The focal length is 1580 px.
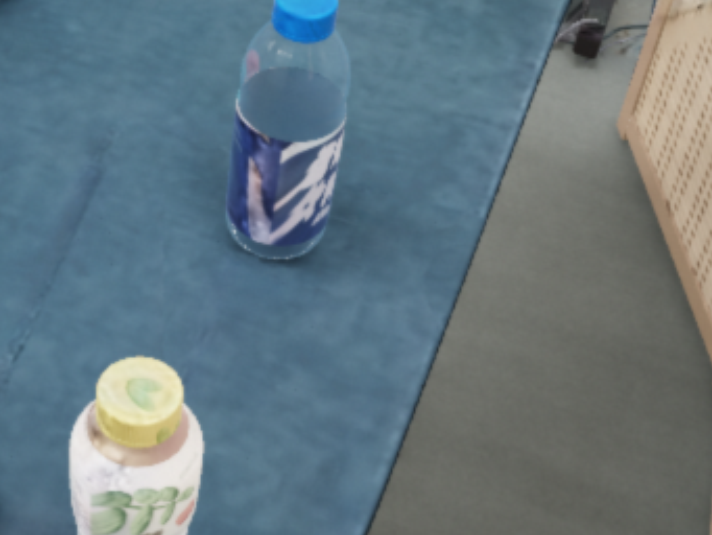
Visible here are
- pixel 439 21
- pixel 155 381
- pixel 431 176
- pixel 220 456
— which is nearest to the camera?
pixel 155 381

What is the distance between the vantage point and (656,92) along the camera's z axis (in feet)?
7.058

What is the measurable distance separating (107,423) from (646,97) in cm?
159.6

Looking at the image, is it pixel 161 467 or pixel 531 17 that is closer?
pixel 161 467

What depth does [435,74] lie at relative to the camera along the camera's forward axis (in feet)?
3.968

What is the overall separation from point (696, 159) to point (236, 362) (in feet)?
3.831

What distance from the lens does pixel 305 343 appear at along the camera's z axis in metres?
1.017

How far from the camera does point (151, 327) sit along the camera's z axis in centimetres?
100.9

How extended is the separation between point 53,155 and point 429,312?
0.285 meters

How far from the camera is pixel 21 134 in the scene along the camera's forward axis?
3.631 ft

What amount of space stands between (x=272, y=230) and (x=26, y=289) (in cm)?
16.3

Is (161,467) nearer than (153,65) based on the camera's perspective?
Yes

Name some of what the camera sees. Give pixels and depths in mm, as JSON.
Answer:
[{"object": "clear bottle", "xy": [291, 203], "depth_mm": 1010}]

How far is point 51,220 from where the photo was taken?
41.63 inches

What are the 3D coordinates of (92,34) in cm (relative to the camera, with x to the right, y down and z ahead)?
(-19.9, -17.6, 118.7)

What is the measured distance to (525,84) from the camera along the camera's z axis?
3.988 ft

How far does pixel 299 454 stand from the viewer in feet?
3.148

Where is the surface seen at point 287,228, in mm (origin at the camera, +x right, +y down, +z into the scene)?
(-45, -25, 1029)
